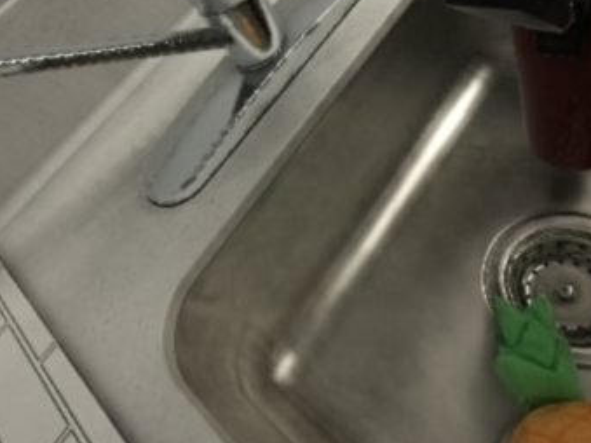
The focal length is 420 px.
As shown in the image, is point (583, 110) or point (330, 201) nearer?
point (583, 110)

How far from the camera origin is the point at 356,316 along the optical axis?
35.4 cm

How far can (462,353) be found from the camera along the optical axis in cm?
30.8

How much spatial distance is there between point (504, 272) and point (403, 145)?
14.1cm

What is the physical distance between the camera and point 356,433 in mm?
312

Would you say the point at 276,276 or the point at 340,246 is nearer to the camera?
the point at 276,276

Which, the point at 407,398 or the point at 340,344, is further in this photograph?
the point at 340,344

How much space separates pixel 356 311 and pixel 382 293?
1.03 inches

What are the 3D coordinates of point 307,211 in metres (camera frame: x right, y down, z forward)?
(0.010, -0.008, 0.326)

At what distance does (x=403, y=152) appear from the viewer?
385mm

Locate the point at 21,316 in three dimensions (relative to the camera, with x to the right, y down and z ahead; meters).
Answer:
(-0.172, 0.059, 0.283)

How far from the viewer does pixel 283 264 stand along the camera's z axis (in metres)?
0.334

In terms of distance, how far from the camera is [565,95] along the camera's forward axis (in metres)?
0.224

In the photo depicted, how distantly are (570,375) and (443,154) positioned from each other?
21.0cm

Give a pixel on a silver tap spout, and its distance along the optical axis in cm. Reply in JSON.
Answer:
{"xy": [257, 25], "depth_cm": 26.0}

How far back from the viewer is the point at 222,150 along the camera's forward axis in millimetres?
276

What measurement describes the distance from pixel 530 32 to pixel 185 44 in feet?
0.632

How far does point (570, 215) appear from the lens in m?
0.319
